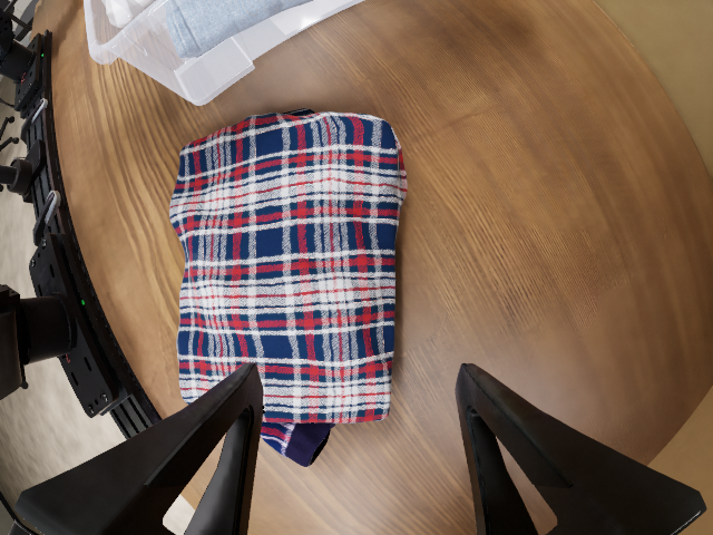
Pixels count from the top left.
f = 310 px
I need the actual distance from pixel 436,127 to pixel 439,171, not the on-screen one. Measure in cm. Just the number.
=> 4.0
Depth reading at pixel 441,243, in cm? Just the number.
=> 24.2
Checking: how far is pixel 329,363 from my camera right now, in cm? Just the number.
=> 19.8
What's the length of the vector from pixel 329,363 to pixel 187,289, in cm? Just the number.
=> 12.5
